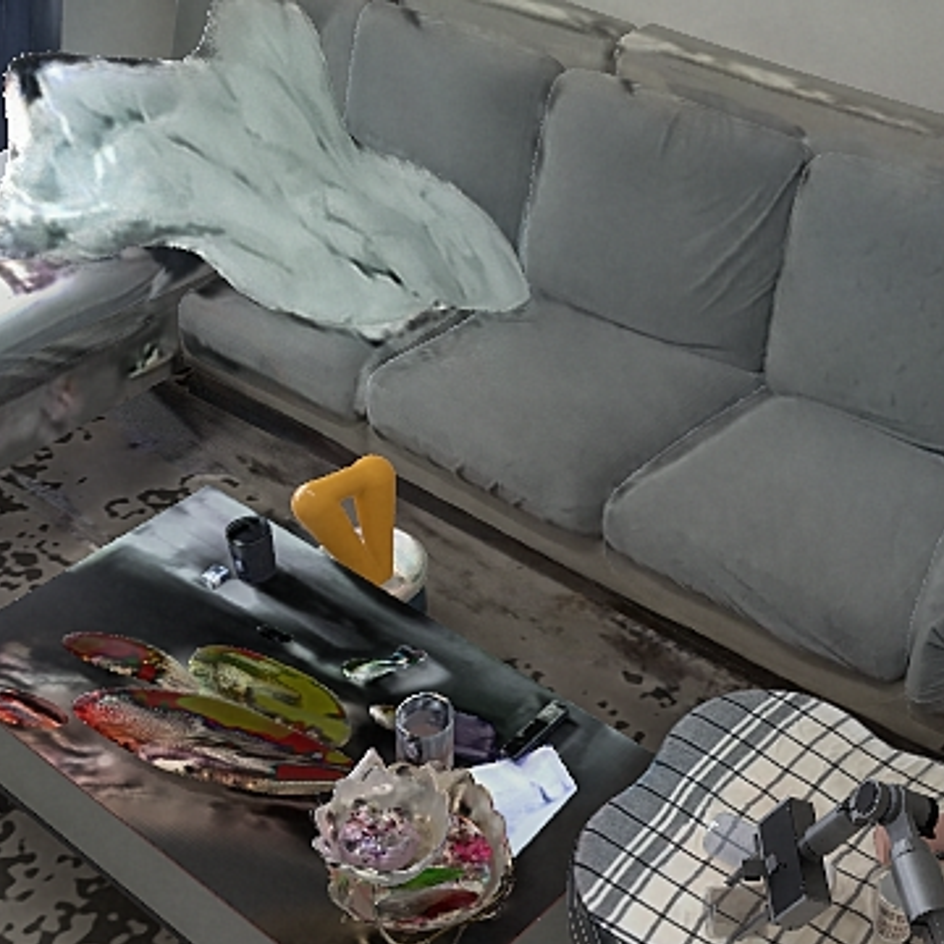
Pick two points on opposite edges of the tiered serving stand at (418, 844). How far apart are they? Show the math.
Real span ~ 29.6 cm
Endpoints: (343, 909), (487, 787)
Apparent span = sqrt((487 - 343)**2 + (909 - 787)**2) = 189 px
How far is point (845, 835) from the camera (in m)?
2.07
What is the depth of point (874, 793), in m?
2.03
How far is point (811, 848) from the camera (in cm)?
210.4
